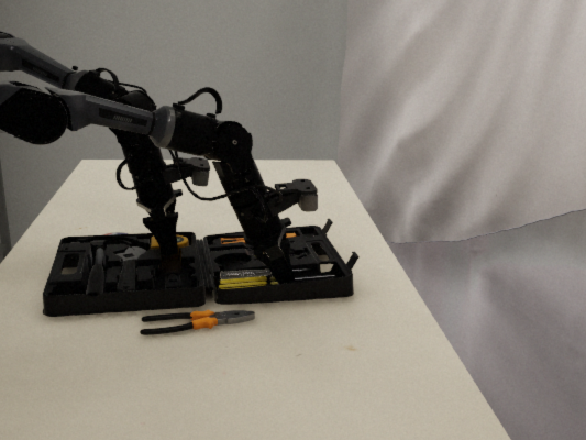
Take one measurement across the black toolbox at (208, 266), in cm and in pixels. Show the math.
Physical size: about 45.8 cm
Opposite edges: (48, 277), (359, 256)
Apparent size = sqrt((359 - 48)^2 + (277 - 256)^2) = 312 px
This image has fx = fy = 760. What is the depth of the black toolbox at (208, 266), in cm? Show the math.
Distance from the camera = focal length * physical size / apparent size = 760 * 45.8 / 312 = 111.6 cm
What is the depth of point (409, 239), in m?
2.15
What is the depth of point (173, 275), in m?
1.17
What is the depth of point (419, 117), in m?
1.97
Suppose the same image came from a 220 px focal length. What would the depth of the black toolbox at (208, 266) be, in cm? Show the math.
Distance from the camera = focal length * physical size / apparent size = 220 * 45.8 / 312 = 32.3 cm
